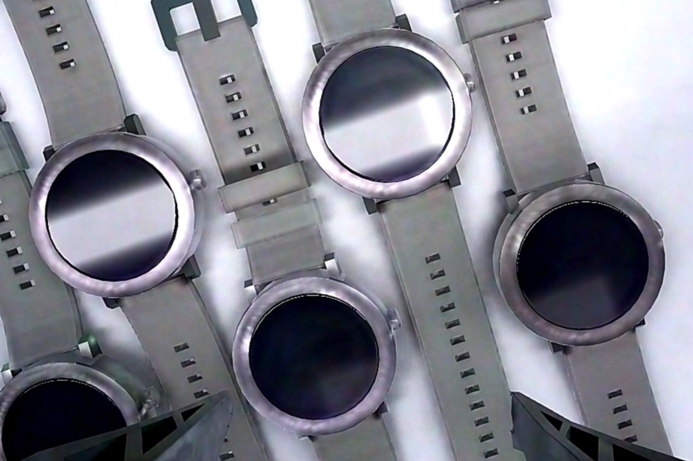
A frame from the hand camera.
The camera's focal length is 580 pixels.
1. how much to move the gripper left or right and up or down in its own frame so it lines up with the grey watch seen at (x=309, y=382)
left 0.019 meters; down 0.013 meters
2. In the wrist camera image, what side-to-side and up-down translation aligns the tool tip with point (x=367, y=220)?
left 0.002 meters; up 0.031 meters
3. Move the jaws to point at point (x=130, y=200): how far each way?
left 0.068 meters; up 0.039 meters
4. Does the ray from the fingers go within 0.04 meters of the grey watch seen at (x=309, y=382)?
yep
